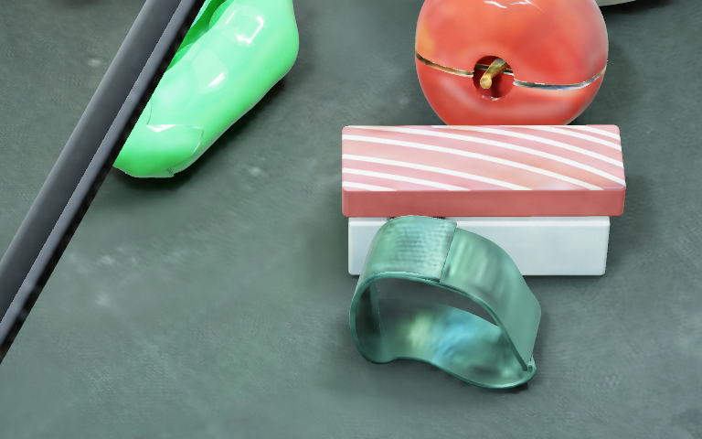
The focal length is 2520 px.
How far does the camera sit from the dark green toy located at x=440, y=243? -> 25.4 in, roughly.
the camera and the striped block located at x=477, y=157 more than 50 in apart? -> Nope
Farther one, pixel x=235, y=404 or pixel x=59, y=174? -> My answer is pixel x=235, y=404.
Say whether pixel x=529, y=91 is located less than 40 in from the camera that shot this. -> Yep
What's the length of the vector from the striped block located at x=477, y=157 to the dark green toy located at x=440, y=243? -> About 1.5 in.
